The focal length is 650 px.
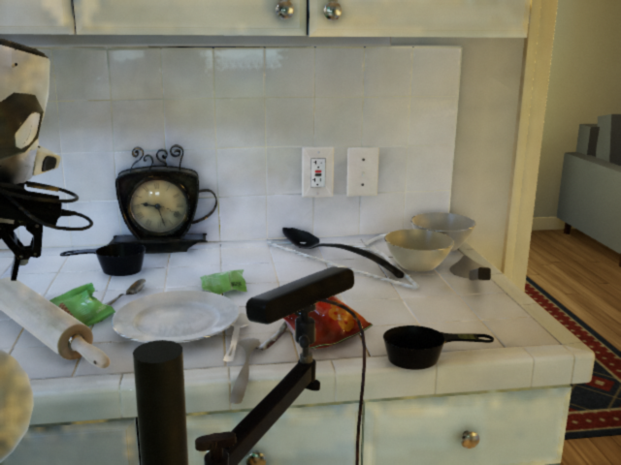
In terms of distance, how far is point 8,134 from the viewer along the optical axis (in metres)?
0.757

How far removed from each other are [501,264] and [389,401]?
769mm

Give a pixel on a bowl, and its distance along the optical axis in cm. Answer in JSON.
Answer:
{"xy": [414, 255], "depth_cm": 133.3}

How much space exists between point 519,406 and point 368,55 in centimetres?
81.8

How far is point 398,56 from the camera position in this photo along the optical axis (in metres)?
1.474

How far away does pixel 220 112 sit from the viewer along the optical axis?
1455 mm

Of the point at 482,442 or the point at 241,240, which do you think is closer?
the point at 482,442

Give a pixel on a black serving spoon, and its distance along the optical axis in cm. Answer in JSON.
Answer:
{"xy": [310, 238], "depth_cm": 153.4}

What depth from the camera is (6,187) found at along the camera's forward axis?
84.6cm

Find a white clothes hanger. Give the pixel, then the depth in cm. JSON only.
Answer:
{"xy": [374, 249], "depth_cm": 149.1}

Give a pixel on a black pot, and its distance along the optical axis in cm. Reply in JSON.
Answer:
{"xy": [416, 344], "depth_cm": 104.1}

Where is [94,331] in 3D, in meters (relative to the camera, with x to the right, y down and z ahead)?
(-0.363, 0.167, 1.101)

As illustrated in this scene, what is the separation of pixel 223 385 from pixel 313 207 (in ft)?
2.214

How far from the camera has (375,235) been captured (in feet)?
5.234

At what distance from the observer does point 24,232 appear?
57.99 inches

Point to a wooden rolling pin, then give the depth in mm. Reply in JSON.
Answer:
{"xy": [67, 334], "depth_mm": 988}

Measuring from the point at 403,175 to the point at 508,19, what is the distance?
1.585 ft

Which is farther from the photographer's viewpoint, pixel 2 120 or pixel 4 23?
pixel 4 23

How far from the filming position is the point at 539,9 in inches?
57.85

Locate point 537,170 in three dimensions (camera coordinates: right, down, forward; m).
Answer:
(0.551, -0.152, 1.592)

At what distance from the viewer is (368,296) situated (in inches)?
49.13

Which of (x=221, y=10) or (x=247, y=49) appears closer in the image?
(x=221, y=10)

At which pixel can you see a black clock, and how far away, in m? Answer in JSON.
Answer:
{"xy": [143, 203], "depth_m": 1.434}
